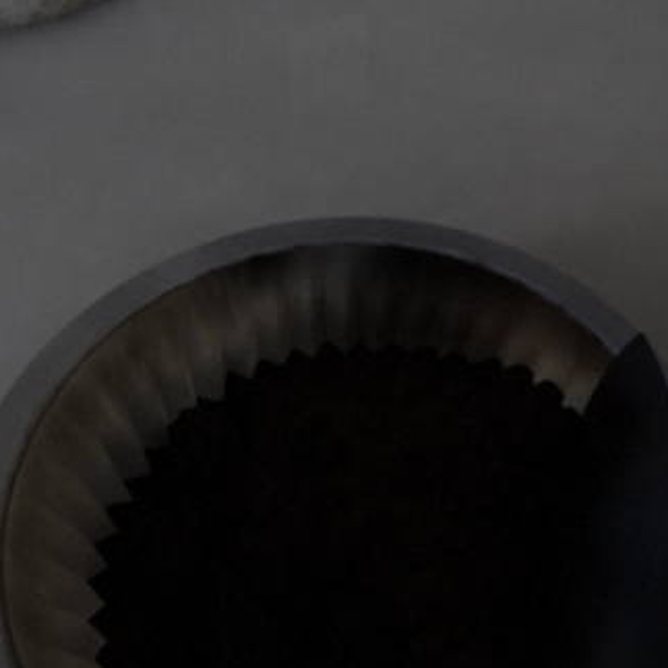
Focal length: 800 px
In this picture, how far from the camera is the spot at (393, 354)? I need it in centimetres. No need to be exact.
The camera is 7 cm from the spot at (393, 354).

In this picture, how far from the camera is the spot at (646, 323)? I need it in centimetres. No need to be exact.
The camera is 12 cm from the spot at (646, 323).

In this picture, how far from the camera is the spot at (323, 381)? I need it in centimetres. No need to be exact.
The camera is 7 cm from the spot at (323, 381).

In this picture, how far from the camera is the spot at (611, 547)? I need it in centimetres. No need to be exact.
The camera is 5 cm from the spot at (611, 547).

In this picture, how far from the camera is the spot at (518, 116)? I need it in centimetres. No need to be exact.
The camera is 16 cm from the spot at (518, 116).

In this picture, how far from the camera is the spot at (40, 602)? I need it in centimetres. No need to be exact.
The camera is 5 cm from the spot at (40, 602).

